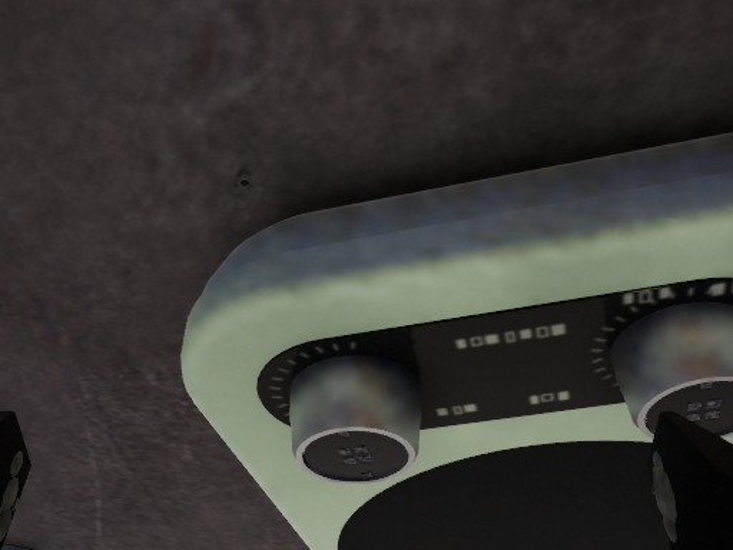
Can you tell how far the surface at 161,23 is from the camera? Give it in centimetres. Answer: 19.2 centimetres
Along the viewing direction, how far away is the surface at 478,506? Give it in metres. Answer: 0.270 metres
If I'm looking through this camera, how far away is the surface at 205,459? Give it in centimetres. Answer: 35.8 centimetres
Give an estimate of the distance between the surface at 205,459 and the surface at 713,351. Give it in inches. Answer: 9.6 inches
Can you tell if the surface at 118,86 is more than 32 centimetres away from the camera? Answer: No
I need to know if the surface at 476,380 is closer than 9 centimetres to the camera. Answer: No
